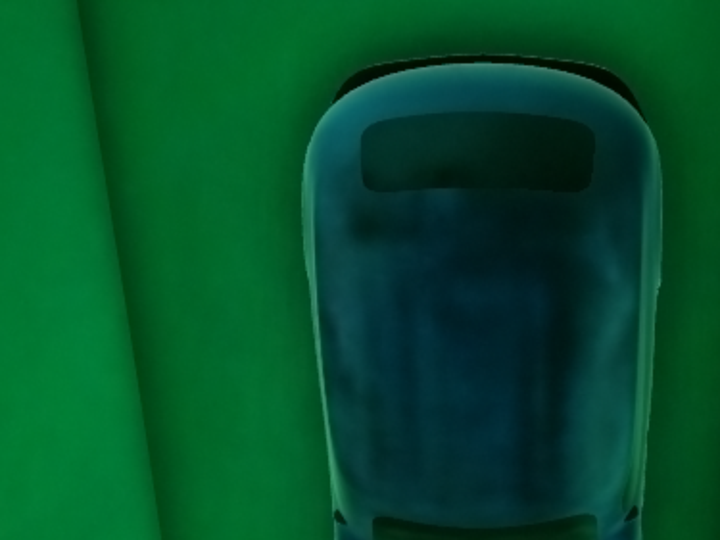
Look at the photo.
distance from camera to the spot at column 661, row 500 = 10.7 cm
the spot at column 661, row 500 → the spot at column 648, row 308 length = 3.3 cm
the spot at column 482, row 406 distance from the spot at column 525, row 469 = 0.7 cm
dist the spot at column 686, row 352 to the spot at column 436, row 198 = 3.9 cm
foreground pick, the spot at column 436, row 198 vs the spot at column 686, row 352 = the spot at column 436, row 198
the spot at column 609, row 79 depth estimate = 9.1 cm
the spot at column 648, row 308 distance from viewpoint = 8.5 cm
